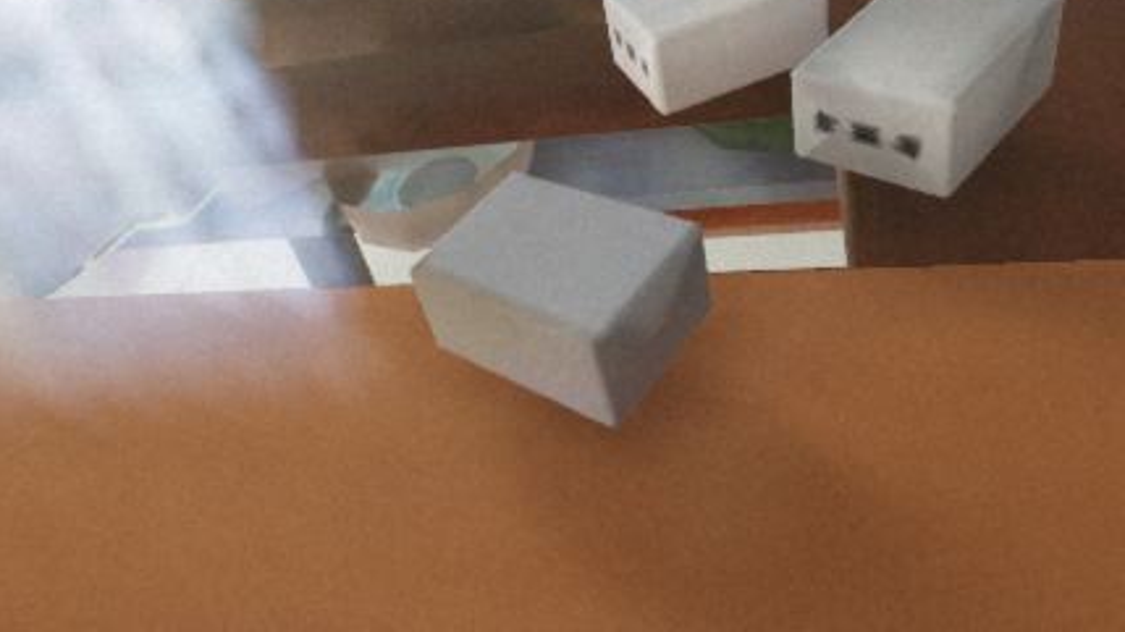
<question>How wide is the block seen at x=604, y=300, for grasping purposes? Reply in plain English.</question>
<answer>The width of the block seen at x=604, y=300 is 36 millimetres.</answer>
